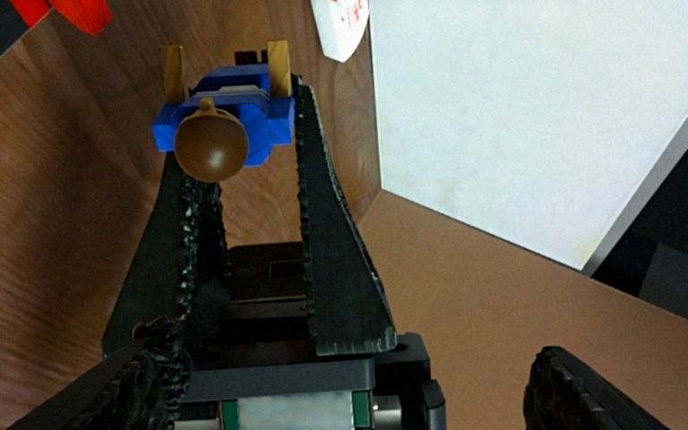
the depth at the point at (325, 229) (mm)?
155mm
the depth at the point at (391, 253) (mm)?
969mm
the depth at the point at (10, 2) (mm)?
193mm
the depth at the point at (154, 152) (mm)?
440mm
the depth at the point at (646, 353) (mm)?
858mm
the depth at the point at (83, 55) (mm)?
345mm
